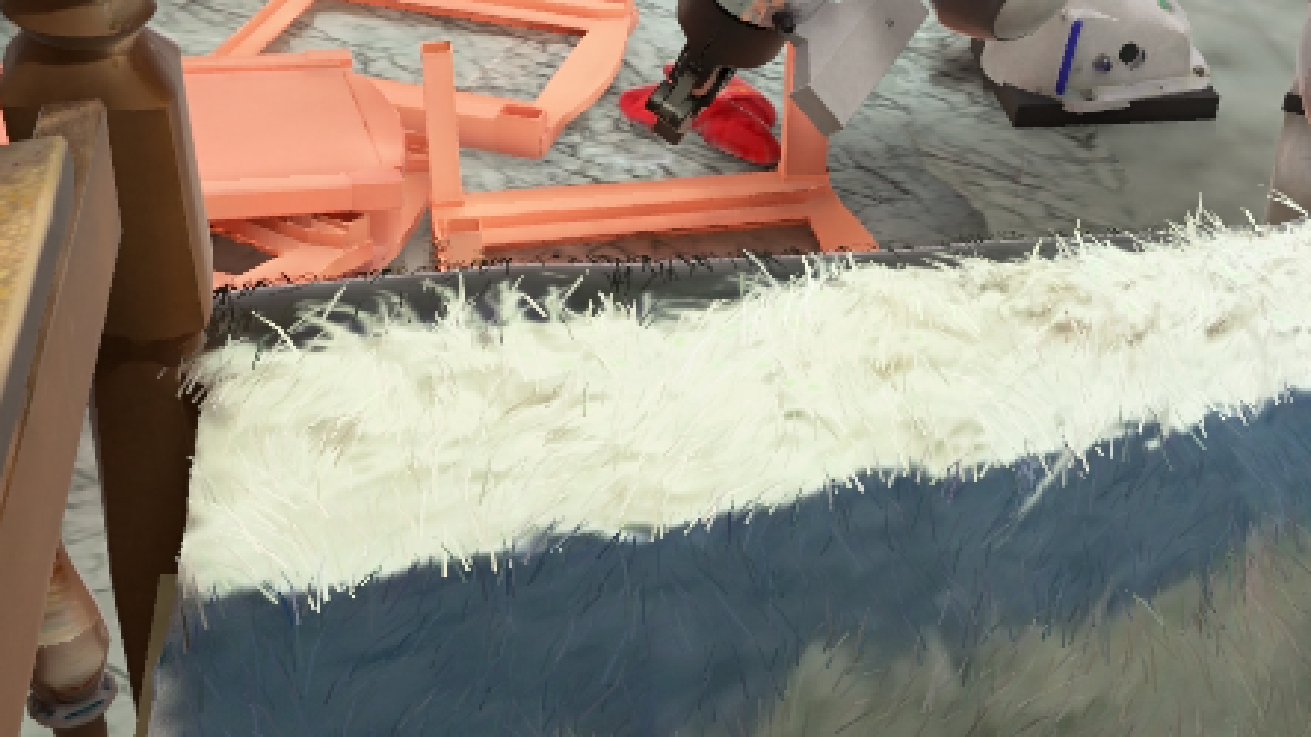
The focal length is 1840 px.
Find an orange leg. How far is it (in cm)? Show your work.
Pixel: (433, 93)
Endpoints: (435, 41), (447, 201)
Span in the image = √((447 − 435)² + (201 − 41)²) = 160 px
True span ≈ 13.3 cm
Distance = focal length × true span ÷ span in the image = 1840 × 13.3 ÷ 160 = 152.9 cm
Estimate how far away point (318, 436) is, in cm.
61.9
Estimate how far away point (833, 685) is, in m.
0.566
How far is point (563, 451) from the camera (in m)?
0.634
